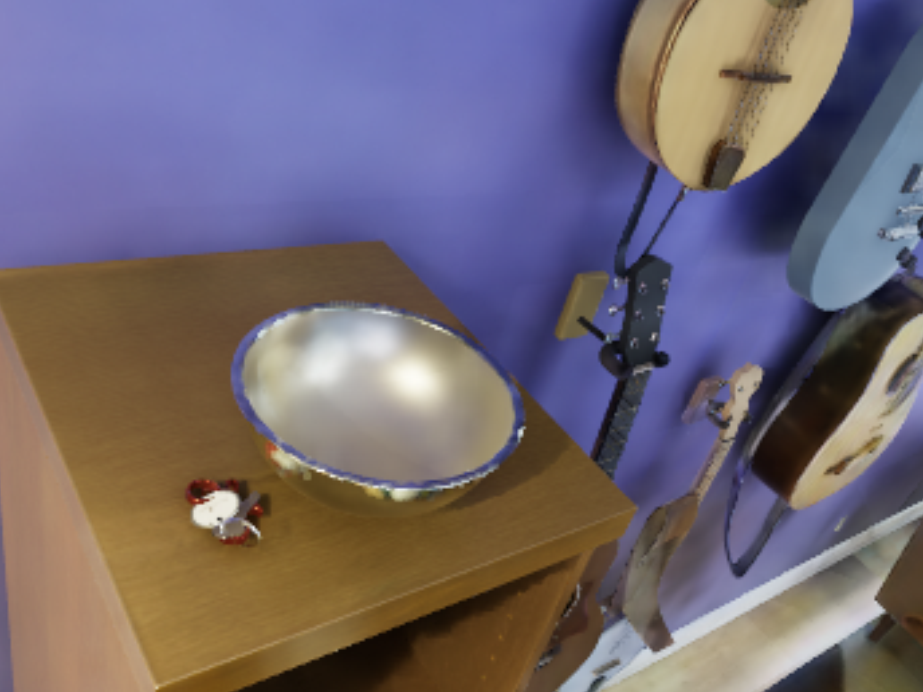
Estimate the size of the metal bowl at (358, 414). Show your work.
Actual size ≈ 18.9 cm
Opposite edges: (242, 409), (522, 409)
Apparent size = 522 - 242 = 280 px
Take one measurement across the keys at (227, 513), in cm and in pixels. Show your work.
Actual size ≈ 4.4 cm
Opposite edges: (190, 513), (262, 513)
Apparent size = 262 - 190 = 72 px
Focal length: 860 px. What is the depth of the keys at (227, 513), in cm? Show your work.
Distance from the camera = focal length * actual size / apparent size = 860 * 4.4 / 72 = 52.6 cm
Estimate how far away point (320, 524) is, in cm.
56.5
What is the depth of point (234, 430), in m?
0.61
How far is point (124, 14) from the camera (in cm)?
63.7
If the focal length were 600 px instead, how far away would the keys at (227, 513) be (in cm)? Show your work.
Distance from the camera = focal length * actual size / apparent size = 600 * 4.4 / 72 = 36.7 cm
